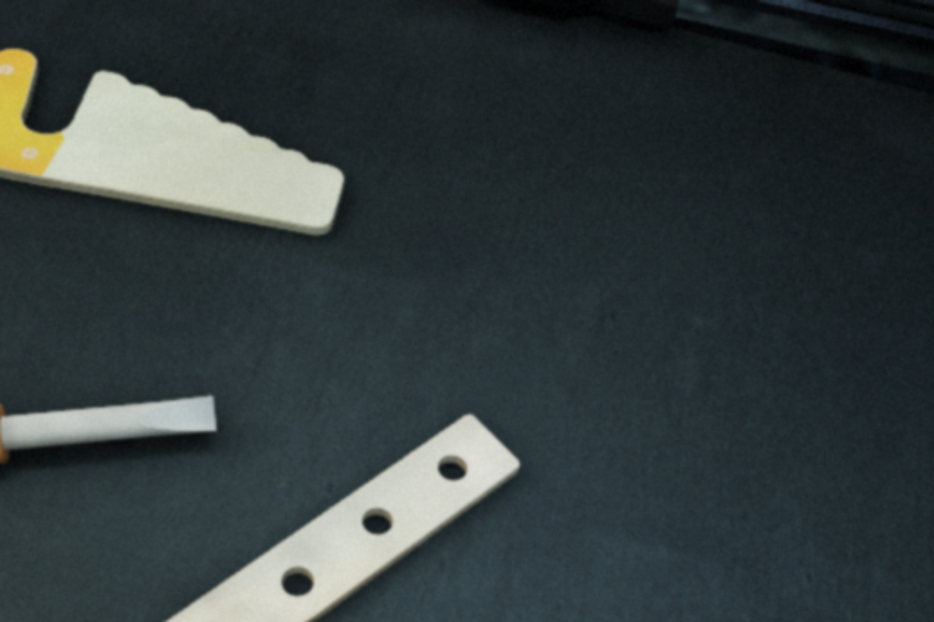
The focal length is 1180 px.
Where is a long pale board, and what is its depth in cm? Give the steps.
Location: (357, 557)
Edges: (306, 524), (353, 592)
Size in pixels = √((353 − 306)² + (592 − 524)²) = 83 px
True size ≈ 3.0 cm
Distance = focal length × true size / size in pixels = 1180 × 3.0 / 83 = 42.7 cm
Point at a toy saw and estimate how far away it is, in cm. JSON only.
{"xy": [181, 146], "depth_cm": 51.5}
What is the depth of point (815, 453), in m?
0.449
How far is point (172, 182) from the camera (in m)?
0.503
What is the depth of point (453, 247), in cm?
49.8
